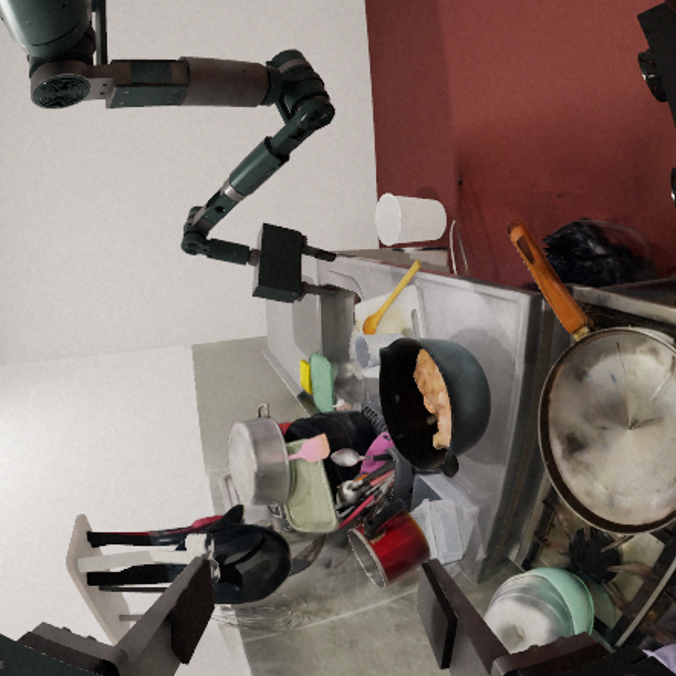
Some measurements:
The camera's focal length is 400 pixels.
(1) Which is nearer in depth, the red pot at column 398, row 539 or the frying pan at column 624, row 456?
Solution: the frying pan
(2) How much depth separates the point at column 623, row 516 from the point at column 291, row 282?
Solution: around 13.6 inches
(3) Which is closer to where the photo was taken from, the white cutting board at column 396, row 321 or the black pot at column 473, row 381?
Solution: the black pot
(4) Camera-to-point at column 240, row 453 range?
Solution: around 33.1 inches
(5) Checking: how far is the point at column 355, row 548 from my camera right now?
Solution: around 28.3 inches
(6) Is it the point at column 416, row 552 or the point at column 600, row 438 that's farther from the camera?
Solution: the point at column 416, row 552
